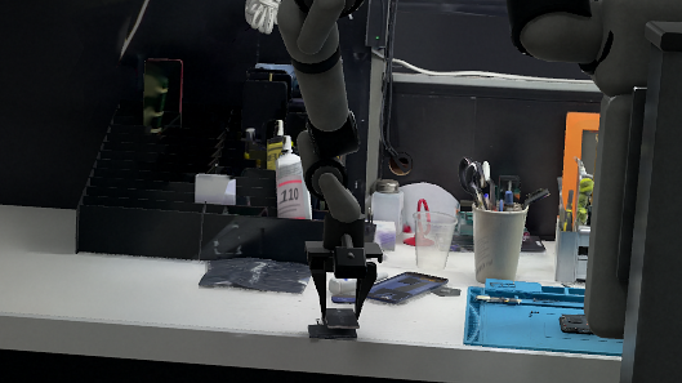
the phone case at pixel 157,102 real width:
0.06 m
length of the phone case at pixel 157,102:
0.11 m
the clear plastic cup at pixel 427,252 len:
0.10 m
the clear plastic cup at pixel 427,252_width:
0.06 m
